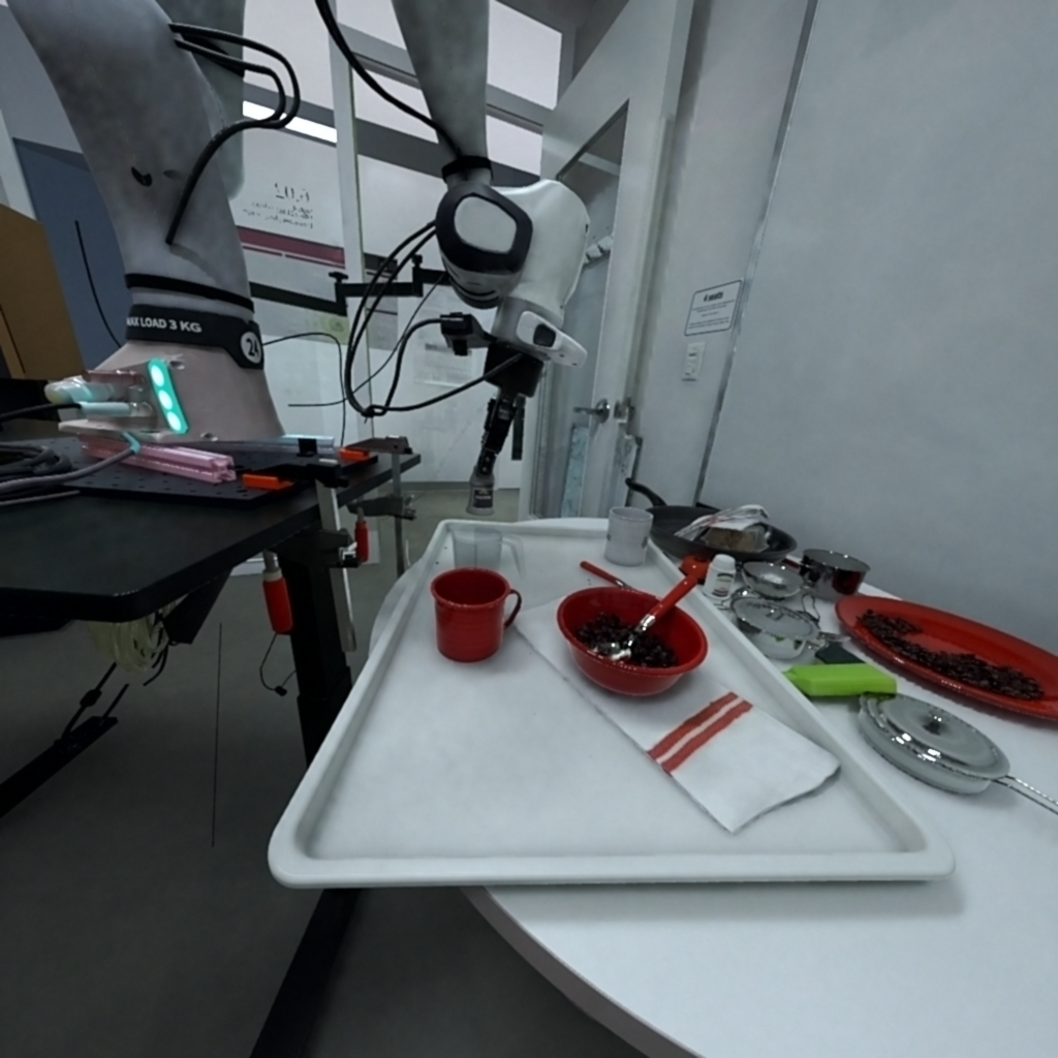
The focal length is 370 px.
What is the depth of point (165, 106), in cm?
32.5
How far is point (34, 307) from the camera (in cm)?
125.0
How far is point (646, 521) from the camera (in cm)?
68.1
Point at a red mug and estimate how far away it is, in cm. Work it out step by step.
Location: (472, 589)
Endpoints: (472, 567), (483, 659)
Span in the image = √((483 − 472)² + (659 − 567)²) = 93 px
Real span ≈ 11.2 cm
Distance = focal length × real span / span in the image = 370 × 11.2 / 93 = 44.6 cm
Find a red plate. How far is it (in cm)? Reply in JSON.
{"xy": [1022, 658], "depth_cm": 50.7}
